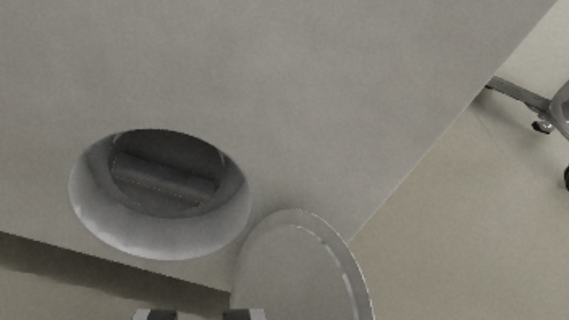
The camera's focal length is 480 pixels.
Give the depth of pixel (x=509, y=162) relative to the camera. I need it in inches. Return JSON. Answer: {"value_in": 33.2}
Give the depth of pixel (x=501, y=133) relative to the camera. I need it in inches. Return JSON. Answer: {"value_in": 37.3}
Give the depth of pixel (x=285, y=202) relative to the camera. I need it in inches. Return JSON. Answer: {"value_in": 10.1}
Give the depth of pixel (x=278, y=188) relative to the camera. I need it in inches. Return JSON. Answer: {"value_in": 9.8}
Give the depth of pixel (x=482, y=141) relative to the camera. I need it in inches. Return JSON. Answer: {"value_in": 34.0}
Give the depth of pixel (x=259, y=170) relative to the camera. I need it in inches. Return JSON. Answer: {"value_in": 9.5}
